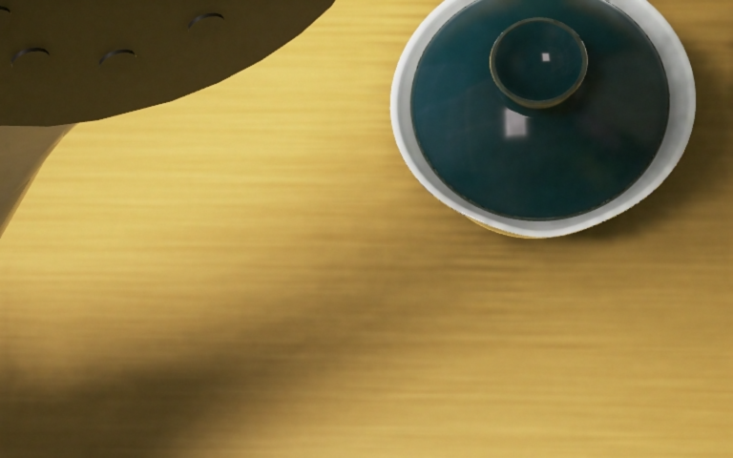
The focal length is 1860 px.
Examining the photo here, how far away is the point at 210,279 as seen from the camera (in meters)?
0.573

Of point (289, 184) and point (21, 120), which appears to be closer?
point (21, 120)

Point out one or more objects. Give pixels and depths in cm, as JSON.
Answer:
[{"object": "teal teaware", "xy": [534, 155], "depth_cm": 51.6}]

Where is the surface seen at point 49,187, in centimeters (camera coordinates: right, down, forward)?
(-10.0, -1.3, 58.9)

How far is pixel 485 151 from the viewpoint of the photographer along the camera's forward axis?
520 millimetres

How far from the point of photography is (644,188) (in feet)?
1.704

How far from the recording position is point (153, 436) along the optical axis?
557 millimetres

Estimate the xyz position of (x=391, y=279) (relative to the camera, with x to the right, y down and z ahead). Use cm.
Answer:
(0.8, 1.5, 56.8)

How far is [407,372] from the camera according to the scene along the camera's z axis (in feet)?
1.827

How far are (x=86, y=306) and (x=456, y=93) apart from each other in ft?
0.448

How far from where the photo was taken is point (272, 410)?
21.92 inches

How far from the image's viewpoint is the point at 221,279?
0.573 metres

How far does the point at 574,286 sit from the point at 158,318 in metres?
0.127

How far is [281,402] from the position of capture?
0.557 m

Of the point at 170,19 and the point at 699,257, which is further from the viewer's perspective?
the point at 699,257

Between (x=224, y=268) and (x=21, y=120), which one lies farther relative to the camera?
(x=224, y=268)

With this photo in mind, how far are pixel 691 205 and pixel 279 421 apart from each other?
141 mm

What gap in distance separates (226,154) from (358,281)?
6.0 centimetres
